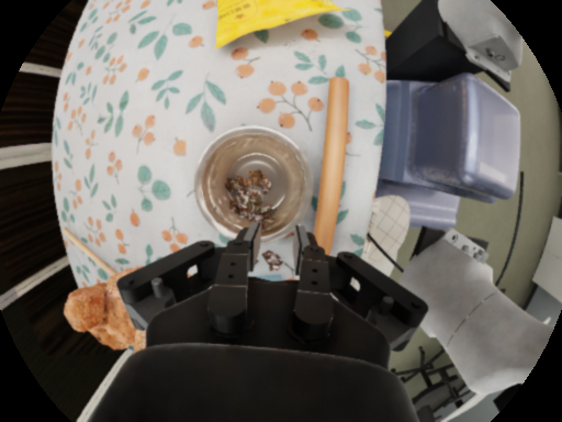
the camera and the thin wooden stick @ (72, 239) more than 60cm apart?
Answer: No
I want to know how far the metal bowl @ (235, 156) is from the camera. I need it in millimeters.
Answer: 246mm
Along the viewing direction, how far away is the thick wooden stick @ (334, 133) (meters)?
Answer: 0.219m
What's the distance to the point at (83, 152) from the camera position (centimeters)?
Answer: 25.7cm
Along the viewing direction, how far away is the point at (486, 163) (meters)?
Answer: 0.206m
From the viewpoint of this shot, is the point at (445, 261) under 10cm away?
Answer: No
